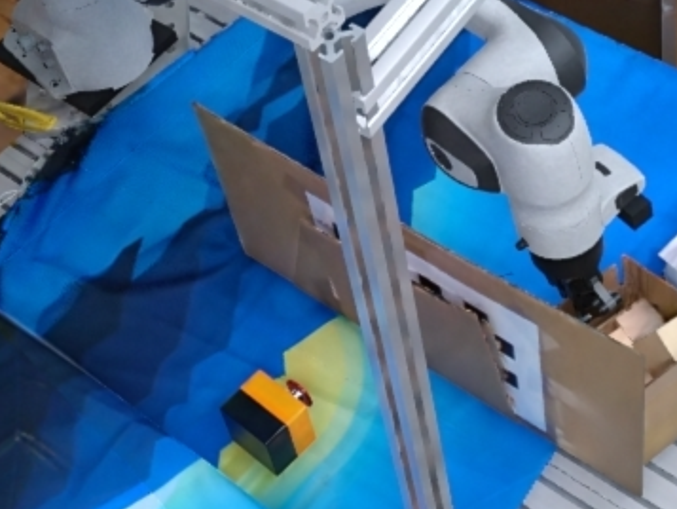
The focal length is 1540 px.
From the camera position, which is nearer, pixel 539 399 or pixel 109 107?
pixel 539 399

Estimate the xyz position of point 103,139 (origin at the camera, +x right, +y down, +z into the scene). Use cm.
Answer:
(-31.2, -15.2, 204.1)

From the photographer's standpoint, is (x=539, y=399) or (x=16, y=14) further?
(x=16, y=14)

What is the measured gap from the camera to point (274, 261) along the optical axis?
1.852 metres

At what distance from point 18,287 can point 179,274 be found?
0.675ft

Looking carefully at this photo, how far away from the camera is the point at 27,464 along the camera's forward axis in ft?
5.460

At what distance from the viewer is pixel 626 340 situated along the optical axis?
63.55 inches

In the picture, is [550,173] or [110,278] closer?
[550,173]

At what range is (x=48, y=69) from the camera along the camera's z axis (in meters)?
2.062

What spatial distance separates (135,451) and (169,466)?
0.046 m

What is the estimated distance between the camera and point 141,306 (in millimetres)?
1875

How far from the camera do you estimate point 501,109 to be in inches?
54.09

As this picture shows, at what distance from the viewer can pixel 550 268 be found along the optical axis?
4.961 feet

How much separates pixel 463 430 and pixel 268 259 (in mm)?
330

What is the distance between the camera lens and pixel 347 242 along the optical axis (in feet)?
3.308

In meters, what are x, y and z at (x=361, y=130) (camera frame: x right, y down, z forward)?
(0.014, -0.075, 0.921)

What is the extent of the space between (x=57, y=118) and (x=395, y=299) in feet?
3.602
